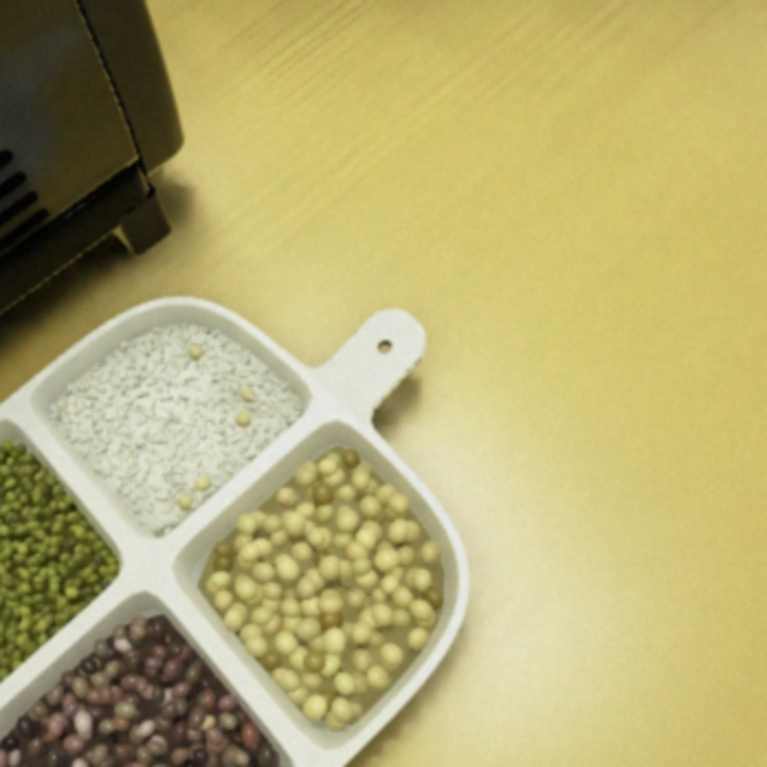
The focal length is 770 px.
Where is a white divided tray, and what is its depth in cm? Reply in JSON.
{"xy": [317, 757], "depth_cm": 21.1}
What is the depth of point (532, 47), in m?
0.320
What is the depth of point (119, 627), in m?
0.239
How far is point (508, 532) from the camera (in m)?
0.246
